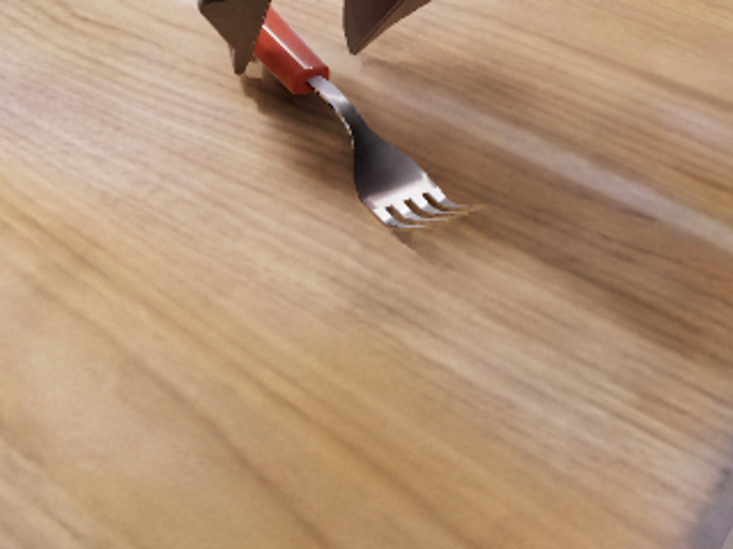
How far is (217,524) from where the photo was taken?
0.25 metres

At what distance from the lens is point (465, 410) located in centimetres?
28.0

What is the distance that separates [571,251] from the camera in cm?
32.7

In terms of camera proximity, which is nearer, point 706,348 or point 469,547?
point 469,547

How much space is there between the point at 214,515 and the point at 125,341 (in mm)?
61

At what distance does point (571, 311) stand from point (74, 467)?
0.14m

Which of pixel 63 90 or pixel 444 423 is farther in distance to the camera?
pixel 63 90

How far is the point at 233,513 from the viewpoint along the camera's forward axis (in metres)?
0.25

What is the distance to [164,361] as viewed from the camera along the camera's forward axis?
11.17 inches

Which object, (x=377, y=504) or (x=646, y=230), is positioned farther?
(x=646, y=230)

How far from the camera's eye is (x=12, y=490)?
25.2cm

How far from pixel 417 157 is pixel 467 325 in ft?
0.25

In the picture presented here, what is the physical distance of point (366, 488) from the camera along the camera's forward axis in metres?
0.26

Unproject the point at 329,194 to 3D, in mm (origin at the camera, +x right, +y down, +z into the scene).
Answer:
(-12, -26, 338)

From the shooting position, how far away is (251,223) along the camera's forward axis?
325mm

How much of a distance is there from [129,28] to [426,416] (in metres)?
0.21

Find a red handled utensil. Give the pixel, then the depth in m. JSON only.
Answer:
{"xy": [380, 180], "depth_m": 0.340}

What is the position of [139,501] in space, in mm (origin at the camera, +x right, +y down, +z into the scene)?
(-55, 55, 252)
